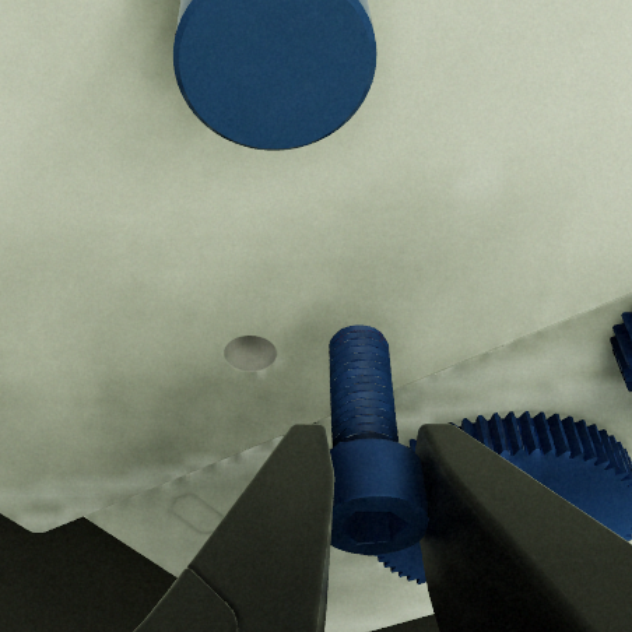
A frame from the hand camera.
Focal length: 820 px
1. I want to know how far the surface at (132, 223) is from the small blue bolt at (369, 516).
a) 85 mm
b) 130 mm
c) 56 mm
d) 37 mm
c
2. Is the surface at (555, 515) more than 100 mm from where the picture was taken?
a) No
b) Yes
a
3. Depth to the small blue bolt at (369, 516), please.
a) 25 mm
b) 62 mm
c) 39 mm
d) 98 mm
d
